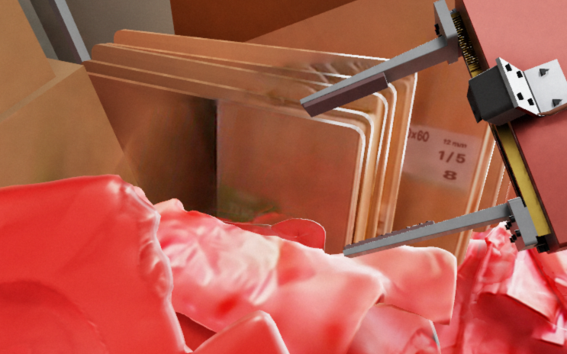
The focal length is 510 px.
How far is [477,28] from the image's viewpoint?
1.001ft

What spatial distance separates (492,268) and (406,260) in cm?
54.7

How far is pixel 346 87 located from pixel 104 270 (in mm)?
187

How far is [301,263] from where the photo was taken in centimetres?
45.2

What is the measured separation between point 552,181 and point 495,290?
67.4cm

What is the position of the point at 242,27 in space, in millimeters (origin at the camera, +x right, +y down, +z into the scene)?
(-72, -251, 879)

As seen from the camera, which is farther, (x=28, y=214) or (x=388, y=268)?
(x=388, y=268)

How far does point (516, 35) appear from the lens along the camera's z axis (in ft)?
0.977

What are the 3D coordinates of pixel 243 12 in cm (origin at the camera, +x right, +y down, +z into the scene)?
(-6.8, -27.0, 86.5)

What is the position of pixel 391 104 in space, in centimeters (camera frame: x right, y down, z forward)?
(14.5, -9.7, 71.9)

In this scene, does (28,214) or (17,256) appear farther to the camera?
(28,214)

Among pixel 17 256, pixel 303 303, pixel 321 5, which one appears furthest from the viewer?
pixel 321 5

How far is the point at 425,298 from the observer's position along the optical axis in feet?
1.493

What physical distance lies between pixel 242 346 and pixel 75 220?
12.6 centimetres

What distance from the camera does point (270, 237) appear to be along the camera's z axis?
49.4 cm

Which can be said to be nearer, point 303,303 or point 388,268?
point 303,303

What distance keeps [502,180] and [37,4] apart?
5.216 feet

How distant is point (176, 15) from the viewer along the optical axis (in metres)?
0.928

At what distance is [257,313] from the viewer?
26.1cm

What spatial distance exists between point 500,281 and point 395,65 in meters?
0.689

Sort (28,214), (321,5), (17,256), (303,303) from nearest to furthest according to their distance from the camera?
(17,256)
(28,214)
(303,303)
(321,5)

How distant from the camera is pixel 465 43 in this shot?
1.058ft

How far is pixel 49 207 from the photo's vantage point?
0.945ft
